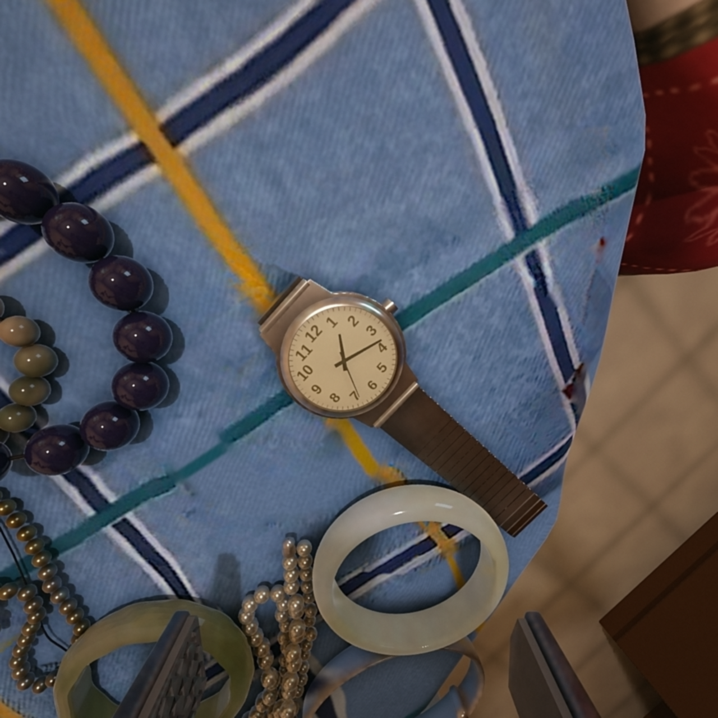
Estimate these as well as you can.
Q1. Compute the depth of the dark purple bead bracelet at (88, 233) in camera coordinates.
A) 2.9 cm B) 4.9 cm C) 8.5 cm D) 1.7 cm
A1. C) 8.5 cm

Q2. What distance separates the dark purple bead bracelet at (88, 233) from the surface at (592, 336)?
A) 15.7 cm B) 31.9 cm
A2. A) 15.7 cm

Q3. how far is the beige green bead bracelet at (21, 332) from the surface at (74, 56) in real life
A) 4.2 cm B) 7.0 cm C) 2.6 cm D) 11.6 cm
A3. B) 7.0 cm

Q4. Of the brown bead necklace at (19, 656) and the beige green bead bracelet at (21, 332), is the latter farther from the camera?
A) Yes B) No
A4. B) No

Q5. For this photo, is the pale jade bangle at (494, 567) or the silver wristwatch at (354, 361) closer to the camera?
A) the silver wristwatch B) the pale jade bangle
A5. A) the silver wristwatch

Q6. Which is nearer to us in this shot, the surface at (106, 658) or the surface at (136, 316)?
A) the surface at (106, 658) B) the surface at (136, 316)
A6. B) the surface at (136, 316)

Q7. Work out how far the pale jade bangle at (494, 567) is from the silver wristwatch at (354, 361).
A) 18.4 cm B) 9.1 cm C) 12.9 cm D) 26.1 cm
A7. B) 9.1 cm

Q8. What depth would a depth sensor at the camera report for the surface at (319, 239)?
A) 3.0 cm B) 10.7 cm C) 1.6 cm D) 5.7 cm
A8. B) 10.7 cm

